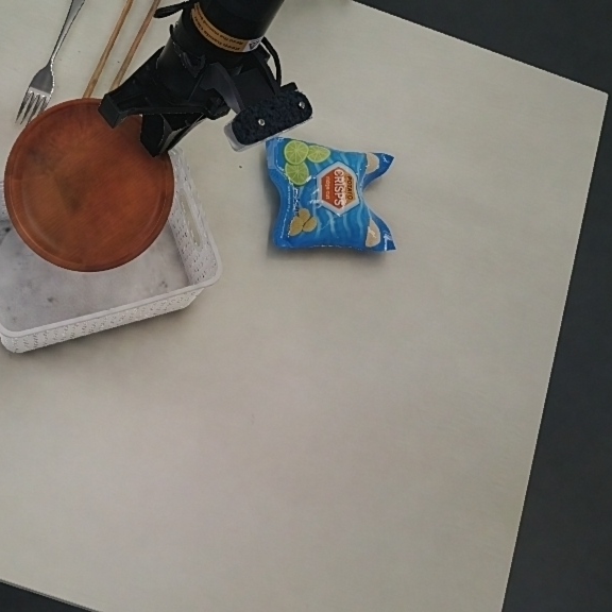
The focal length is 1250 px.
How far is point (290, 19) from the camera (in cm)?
134.0
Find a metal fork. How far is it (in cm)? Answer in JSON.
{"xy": [40, 84], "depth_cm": 126.4}
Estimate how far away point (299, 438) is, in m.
1.20
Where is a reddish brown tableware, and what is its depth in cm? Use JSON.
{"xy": [74, 159], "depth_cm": 107.1}
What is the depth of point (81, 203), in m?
1.07
